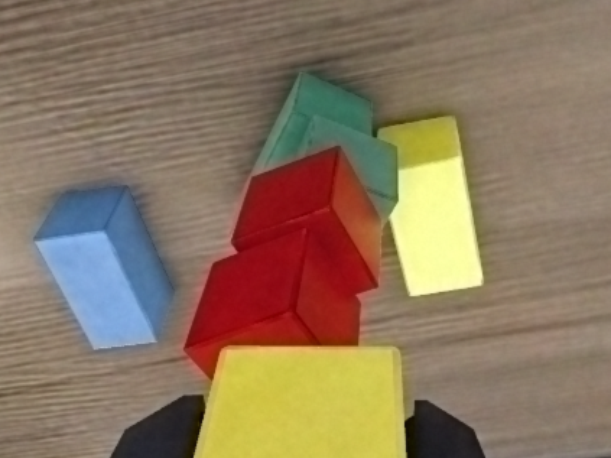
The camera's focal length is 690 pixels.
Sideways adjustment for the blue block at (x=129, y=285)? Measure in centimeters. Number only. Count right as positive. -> -8
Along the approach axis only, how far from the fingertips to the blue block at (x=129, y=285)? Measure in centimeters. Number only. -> 12
